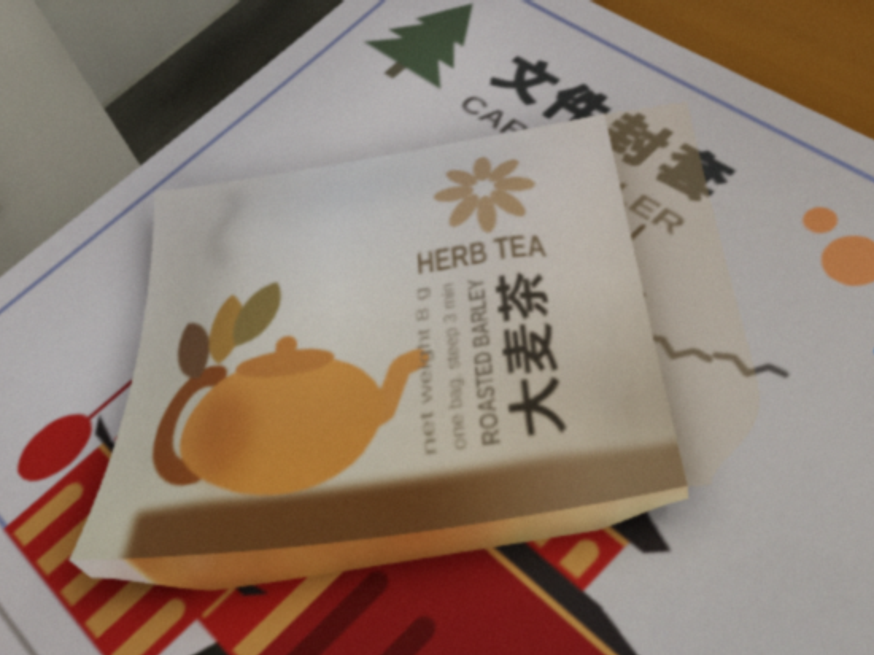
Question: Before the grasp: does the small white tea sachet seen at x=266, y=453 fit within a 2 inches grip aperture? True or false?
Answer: False.

